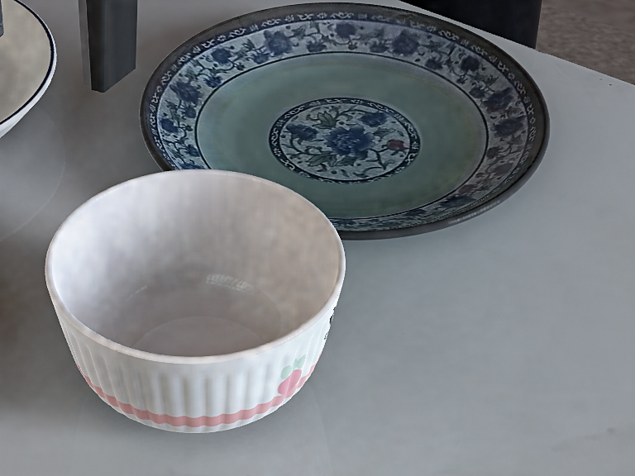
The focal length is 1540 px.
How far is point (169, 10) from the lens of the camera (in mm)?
852

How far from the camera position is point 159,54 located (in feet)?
2.679

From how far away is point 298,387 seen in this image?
0.595 meters

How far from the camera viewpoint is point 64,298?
59.7 cm

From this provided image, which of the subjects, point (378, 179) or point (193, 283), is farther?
point (378, 179)

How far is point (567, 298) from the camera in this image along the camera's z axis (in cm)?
67.3

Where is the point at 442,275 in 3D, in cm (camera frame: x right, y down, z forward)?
(5.6, 1.7, 68.3)

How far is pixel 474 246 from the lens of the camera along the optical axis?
2.294 feet

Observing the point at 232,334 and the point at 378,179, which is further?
the point at 378,179

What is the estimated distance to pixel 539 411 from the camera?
24.36 inches

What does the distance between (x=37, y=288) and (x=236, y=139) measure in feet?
0.439

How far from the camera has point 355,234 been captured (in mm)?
665

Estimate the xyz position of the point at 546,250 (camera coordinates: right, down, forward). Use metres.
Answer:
(0.104, 0.006, 0.699)

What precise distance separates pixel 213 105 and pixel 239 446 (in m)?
0.222

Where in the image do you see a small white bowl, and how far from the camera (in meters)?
[164, 261], 0.647 meters

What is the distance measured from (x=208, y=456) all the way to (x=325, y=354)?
0.074 metres

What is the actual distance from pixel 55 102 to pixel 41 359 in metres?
0.188

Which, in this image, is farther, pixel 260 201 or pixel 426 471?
pixel 260 201
